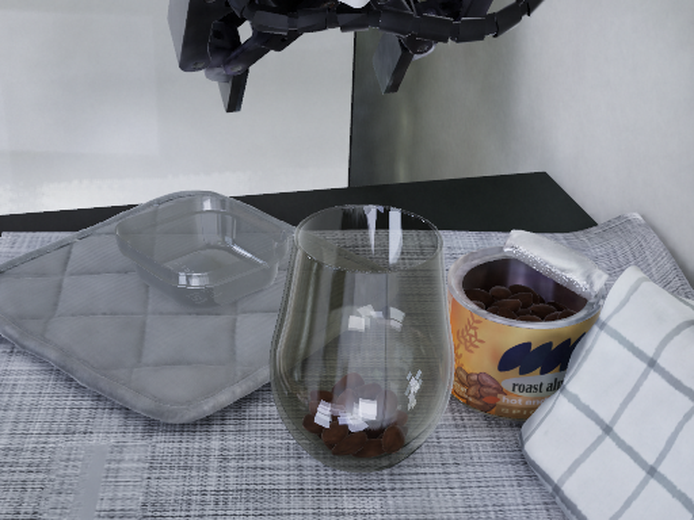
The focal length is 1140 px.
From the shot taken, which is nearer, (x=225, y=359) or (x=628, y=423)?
(x=628, y=423)

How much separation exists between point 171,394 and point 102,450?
0.158ft

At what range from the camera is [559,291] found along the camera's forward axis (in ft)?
2.156

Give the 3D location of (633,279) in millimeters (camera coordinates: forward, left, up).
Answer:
(579, -146, -10)

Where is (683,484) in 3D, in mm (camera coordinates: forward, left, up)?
(507, -150, -100)

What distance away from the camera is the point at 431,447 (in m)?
0.591

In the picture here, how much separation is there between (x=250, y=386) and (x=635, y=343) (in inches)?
8.06

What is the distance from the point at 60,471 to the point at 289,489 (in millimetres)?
114

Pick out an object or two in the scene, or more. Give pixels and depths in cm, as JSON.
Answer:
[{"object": "glass cup", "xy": [378, 379], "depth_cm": 51.6}, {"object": "clear plastic container", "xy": [168, 252], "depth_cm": 73.2}]

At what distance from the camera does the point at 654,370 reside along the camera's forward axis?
545 millimetres

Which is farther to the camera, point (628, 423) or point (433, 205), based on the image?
point (433, 205)

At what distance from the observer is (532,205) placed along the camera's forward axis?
0.854m

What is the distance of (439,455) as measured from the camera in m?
0.585

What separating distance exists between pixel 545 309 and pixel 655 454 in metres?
0.131

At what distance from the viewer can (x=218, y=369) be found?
0.627 meters

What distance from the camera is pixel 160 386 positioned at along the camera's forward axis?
2.007 feet

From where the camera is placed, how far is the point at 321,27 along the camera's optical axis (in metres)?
0.447
